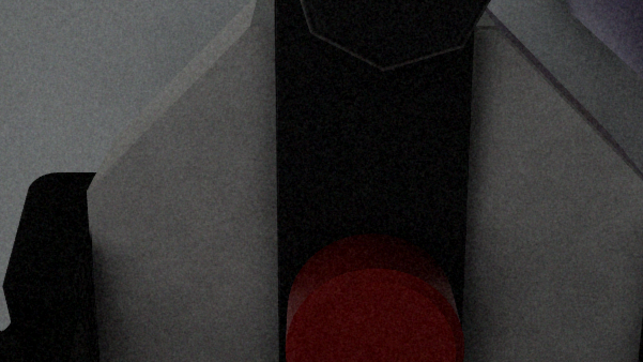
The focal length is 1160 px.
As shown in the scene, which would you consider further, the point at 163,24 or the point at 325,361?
the point at 163,24

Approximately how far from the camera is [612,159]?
0.124m

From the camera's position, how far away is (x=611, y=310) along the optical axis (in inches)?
5.10

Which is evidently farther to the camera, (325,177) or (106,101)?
(106,101)

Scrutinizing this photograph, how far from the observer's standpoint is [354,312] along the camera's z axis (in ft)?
0.377

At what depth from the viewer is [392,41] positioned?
0.086 meters

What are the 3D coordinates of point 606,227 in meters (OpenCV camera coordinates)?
(0.031, 0.005, 0.126)

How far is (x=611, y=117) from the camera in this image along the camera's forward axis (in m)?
0.258

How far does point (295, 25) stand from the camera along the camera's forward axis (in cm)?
11.6

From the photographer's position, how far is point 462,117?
0.119 m

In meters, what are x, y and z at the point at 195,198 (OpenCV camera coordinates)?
(-0.014, 0.002, 0.125)

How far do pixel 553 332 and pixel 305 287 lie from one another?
31 mm

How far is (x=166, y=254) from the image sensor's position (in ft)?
0.417

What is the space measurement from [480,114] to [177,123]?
0.032m

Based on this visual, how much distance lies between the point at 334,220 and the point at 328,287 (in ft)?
0.033

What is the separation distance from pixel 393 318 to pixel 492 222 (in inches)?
0.71

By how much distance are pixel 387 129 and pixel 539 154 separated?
17mm

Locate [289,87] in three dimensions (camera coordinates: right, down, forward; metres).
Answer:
(-0.003, -0.009, 0.118)

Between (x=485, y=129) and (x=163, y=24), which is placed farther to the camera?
(x=163, y=24)

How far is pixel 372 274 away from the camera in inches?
4.50
